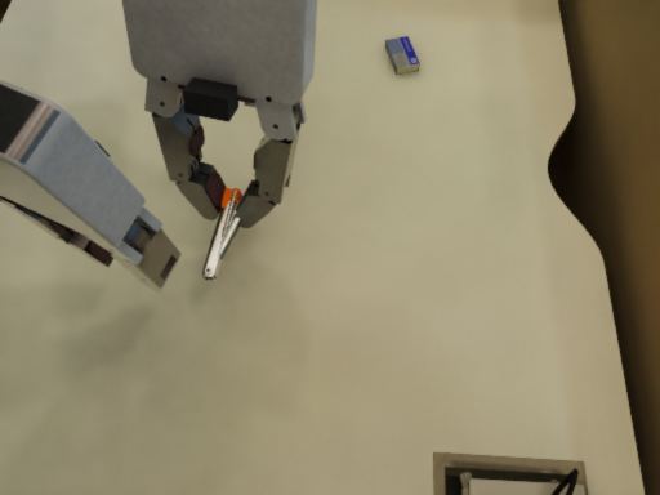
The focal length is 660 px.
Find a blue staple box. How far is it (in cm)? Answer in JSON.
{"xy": [400, 54], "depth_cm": 88.2}
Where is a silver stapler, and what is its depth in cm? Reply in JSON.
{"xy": [233, 196], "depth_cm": 67.9}
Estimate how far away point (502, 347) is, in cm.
67.6
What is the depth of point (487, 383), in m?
0.66
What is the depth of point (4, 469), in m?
0.62
